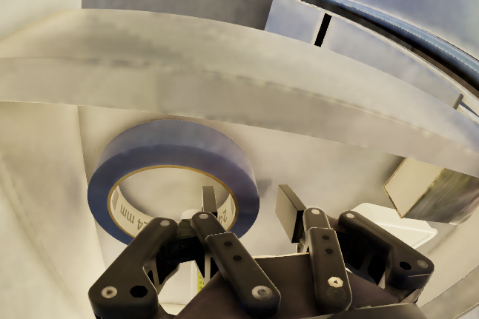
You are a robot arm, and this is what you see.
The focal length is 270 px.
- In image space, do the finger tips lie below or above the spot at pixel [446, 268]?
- Above.
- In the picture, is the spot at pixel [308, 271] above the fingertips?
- No.
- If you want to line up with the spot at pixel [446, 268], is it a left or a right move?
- Right.
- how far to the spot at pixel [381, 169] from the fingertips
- About 115 mm.
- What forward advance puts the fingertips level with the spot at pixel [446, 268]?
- About 29 mm.
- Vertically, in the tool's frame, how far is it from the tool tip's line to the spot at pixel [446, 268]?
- Down 152 mm.
